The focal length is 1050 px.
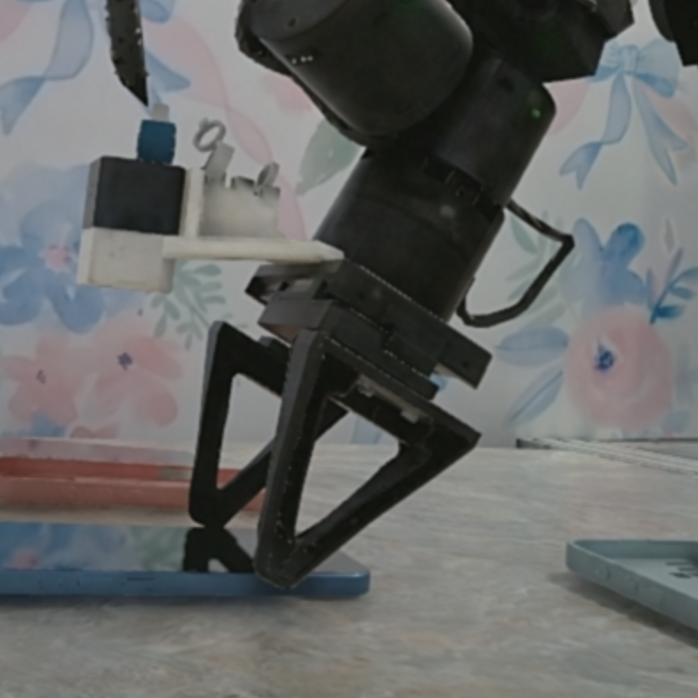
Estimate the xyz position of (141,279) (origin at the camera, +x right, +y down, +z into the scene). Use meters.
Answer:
(-0.071, -0.024, 0.353)

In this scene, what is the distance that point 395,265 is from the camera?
37.7 cm

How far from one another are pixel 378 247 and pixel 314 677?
0.153m

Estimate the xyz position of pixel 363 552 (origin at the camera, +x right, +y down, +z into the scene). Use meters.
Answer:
(0.005, 0.084, 0.451)

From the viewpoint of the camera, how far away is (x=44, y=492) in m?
0.482

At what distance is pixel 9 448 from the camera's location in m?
0.598

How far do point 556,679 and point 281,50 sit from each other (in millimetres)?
212

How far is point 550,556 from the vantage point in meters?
0.477

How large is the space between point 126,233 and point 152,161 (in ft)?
0.104

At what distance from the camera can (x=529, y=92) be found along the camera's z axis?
0.395 m

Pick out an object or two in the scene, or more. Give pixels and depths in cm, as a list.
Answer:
- pink phone case [154,494]: 49.9 cm

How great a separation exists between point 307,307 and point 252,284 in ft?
0.290

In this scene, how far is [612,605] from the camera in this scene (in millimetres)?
397

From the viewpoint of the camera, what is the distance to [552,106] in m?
0.407

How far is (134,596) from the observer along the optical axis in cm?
35.1

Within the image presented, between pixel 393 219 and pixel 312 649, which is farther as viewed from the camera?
pixel 393 219

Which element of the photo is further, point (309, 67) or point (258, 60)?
point (258, 60)

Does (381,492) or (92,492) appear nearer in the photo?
(381,492)
